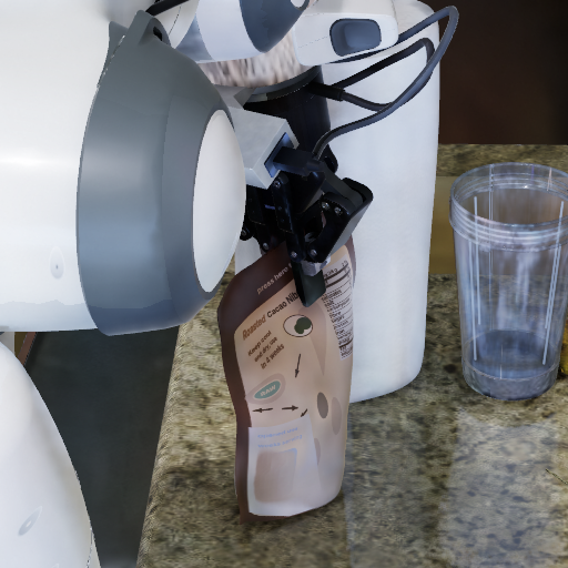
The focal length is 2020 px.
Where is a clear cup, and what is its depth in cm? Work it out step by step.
Pixel: (506, 361)
Edges: (508, 161), (508, 400)
Apparent size = 400 - 161 = 239 px
True size ≈ 17.8 cm
Depth = focal length × true size / apparent size = 2020 × 17.8 / 239 = 150.4 cm
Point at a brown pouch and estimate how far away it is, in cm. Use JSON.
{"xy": [296, 342], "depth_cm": 134.2}
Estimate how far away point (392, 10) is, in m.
1.22
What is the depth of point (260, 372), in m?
1.32
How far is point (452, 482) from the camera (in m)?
1.43
